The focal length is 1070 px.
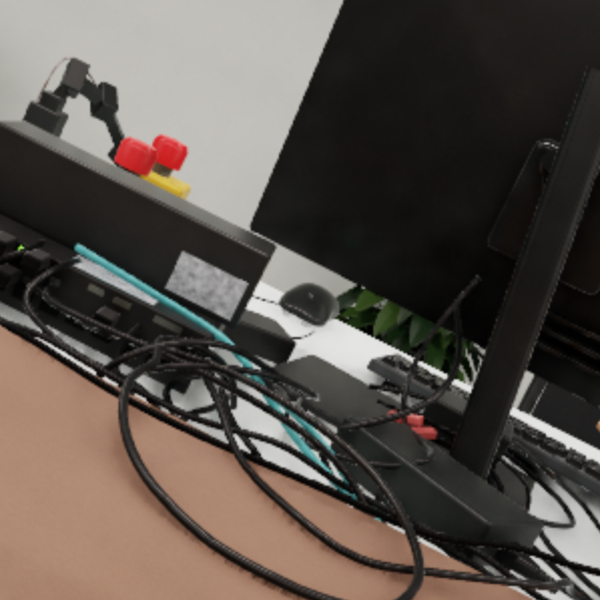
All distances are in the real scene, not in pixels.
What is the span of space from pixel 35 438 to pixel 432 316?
1.715 ft

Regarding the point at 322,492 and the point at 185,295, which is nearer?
the point at 322,492

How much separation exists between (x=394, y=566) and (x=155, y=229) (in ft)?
1.063

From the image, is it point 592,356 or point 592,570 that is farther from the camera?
point 592,356

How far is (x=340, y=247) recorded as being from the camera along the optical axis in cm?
101.7

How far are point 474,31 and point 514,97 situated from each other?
0.220 feet

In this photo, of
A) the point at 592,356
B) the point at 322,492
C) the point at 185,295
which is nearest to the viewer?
the point at 322,492

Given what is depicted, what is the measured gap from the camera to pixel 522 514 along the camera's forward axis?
30.62 inches

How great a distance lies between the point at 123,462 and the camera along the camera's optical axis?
586mm

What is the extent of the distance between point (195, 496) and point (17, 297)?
259 mm

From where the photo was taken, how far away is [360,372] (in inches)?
45.63

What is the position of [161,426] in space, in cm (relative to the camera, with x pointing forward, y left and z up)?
(67.1, 8.8, -8.0)

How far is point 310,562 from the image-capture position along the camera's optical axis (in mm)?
583

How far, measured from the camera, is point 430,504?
0.749 metres

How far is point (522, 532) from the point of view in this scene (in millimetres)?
762

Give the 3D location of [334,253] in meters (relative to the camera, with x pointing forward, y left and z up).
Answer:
(1.023, -0.031, 0.043)

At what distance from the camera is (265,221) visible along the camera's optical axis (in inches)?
41.08
